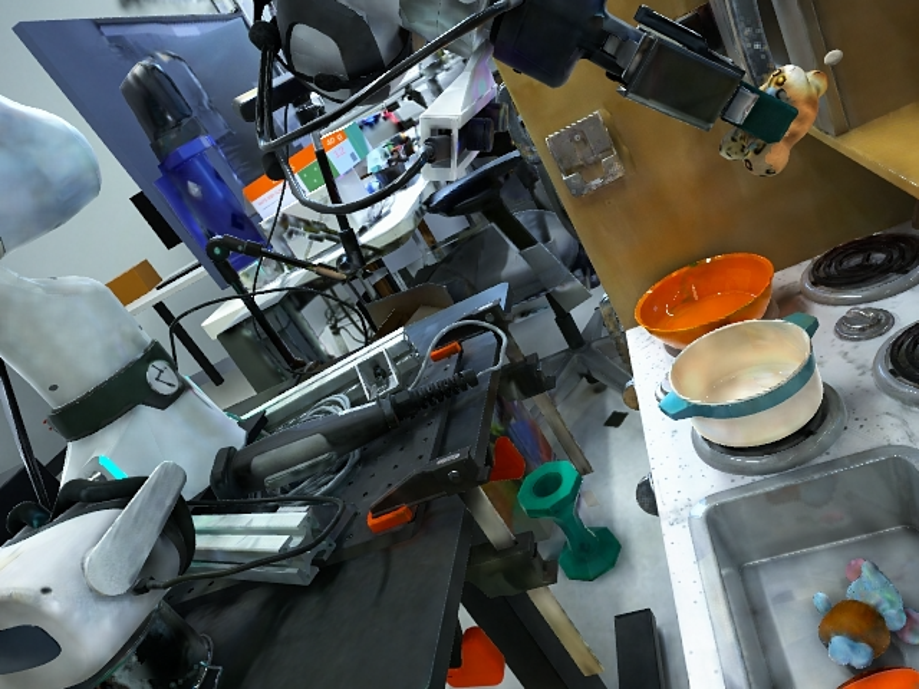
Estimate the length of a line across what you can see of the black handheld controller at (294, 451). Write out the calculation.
Physical span ≈ 22.4 cm
Edge pixels: (209, 481), (443, 401)
Apparent span = √((443 − 209)² + (481 − 401)²) = 247 px
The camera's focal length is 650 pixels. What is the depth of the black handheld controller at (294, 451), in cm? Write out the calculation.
Depth = focal length × physical span / apparent span = 650 × 22.4 / 247 = 58.9 cm
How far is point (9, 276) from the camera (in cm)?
56.5
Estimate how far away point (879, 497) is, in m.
0.53
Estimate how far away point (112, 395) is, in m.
0.61
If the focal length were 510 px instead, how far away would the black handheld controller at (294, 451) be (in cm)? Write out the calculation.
Depth = focal length × physical span / apparent span = 510 × 22.4 / 247 = 46.3 cm
